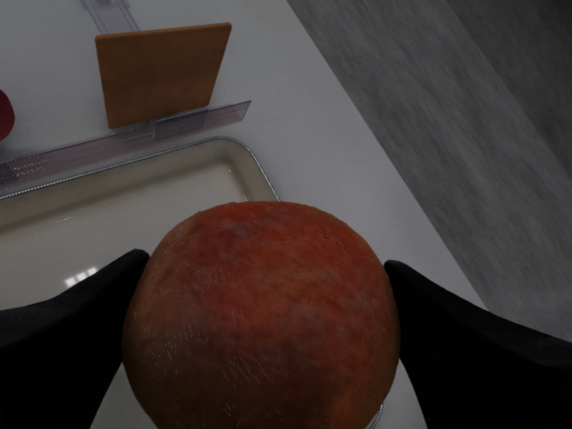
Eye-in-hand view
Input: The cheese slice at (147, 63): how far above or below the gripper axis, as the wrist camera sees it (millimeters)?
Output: 84 mm up.
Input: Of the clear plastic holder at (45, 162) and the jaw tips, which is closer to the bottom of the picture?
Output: The jaw tips.
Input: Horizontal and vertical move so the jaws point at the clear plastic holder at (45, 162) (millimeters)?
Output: 143 mm left, 26 mm up.
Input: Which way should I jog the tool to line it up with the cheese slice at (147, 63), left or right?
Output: Left.
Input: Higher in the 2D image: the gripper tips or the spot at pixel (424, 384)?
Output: The gripper tips.
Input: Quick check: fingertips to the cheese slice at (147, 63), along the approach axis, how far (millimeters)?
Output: 124 mm.
